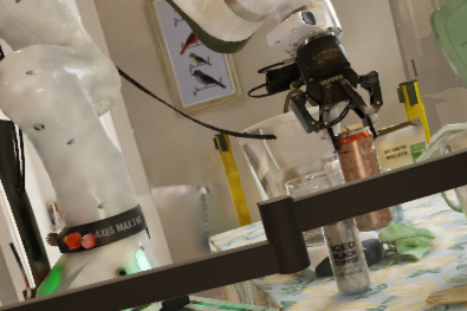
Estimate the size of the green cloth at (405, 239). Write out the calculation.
Physical span ≈ 9.7 cm
Edges: (379, 233), (432, 246)
Span in pixels = sqrt((432 - 379)^2 + (246 - 233)^2) = 55 px
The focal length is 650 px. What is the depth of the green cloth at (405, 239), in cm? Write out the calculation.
Depth = focal length * physical span / span in pixels = 650 * 9.7 / 55 = 114.6 cm
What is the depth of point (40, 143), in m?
0.876
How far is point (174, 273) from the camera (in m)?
0.481
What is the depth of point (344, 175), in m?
1.000
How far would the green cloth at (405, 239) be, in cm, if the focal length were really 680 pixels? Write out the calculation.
Depth = focal length * physical span / span in pixels = 680 * 9.7 / 55 = 119.9 cm
